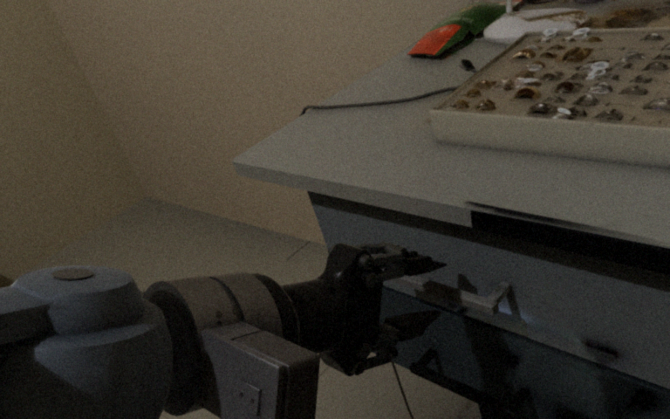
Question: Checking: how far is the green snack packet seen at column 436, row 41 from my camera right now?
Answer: The depth is 76.0 centimetres.

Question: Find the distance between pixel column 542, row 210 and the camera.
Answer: Around 41.0 centimetres.

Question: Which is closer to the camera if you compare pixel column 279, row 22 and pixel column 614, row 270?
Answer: Pixel column 614, row 270 is closest.

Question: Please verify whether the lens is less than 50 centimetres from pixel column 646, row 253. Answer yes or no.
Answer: Yes.

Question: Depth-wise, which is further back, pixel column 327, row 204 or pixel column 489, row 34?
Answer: The more distant is pixel column 489, row 34.

